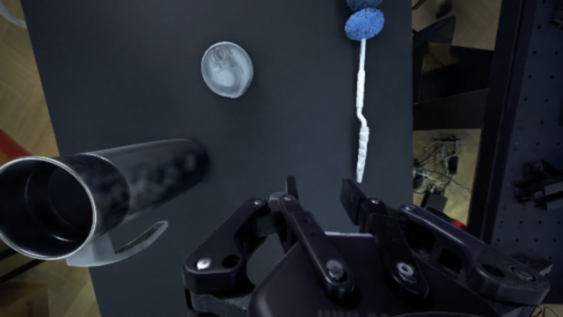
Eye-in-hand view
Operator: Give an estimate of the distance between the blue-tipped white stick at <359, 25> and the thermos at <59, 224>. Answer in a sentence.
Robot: The straight-line distance between the blue-tipped white stick at <359, 25> and the thermos at <59, 224> is 442 millimeters.
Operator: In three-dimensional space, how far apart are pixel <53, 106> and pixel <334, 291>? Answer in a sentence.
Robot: Pixel <334, 291> lies at a distance from pixel <53, 106> of about 551 millimeters.
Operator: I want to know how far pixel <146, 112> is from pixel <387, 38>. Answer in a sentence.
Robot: The distance from pixel <146, 112> to pixel <387, 38> is 467 millimeters.
